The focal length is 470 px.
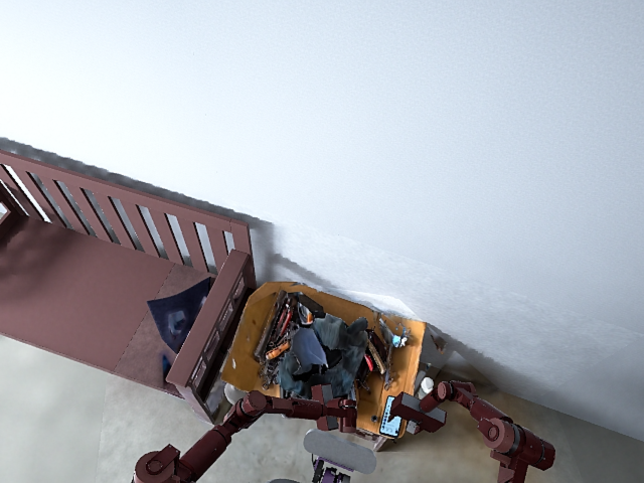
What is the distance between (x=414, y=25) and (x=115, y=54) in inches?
35.95

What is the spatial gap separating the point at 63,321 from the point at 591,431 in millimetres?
2558

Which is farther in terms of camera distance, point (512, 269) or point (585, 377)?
point (585, 377)

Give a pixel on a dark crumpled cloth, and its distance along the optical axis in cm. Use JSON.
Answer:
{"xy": [357, 342], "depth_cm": 195.7}

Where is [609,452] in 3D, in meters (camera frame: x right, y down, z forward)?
(1.384, 1.015, 2.258)

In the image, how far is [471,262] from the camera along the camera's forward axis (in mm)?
1623

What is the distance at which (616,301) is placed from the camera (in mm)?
1526

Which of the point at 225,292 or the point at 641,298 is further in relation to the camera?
the point at 225,292

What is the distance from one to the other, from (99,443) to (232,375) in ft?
2.64

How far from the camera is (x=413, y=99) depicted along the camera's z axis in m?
1.17

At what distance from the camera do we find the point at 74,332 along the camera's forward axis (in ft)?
6.83

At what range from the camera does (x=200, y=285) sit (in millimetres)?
2223

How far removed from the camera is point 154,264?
2291 millimetres

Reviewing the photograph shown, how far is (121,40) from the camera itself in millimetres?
1355

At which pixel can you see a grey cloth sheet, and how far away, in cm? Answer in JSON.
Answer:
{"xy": [312, 354], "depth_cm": 192.6}

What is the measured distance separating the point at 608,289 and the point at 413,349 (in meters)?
0.81

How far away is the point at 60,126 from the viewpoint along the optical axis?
182.6 centimetres

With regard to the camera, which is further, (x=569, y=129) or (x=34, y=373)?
(x=34, y=373)

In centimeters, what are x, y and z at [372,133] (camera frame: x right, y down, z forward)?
(14.2, -30.2, 130.9)
